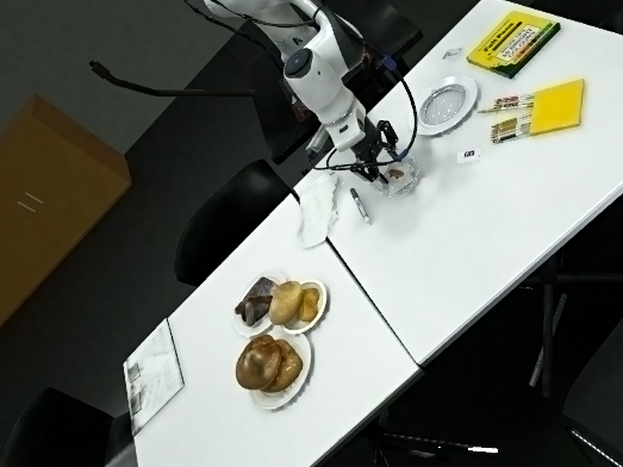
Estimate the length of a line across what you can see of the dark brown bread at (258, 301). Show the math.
Physical size ≈ 12.6 cm
Edges: (243, 320), (274, 282)
Size in pixels = √((274 − 243)² + (320 − 282)²) = 49 px
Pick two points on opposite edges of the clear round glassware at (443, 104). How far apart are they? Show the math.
Physical size ≈ 12.1 cm
Edges: (420, 112), (465, 97)
Size in pixels = √((465 − 420)² + (112 − 97)²) = 47 px
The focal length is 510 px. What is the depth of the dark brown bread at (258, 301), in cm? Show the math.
Distance = focal length × physical size / size in pixels = 510 × 12.6 / 49 = 131.1 cm
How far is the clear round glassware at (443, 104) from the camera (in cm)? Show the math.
Distance = focal length × physical size / size in pixels = 510 × 12.1 / 47 = 131.3 cm
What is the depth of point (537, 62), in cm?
117.3
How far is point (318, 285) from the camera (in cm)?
122.8
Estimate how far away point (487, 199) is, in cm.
106.5
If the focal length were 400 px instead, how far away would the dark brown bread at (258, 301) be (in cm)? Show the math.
Distance = focal length × physical size / size in pixels = 400 × 12.6 / 49 = 102.9 cm
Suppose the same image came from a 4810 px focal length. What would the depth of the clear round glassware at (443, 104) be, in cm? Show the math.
Distance = focal length × physical size / size in pixels = 4810 × 12.1 / 47 = 1238.3 cm
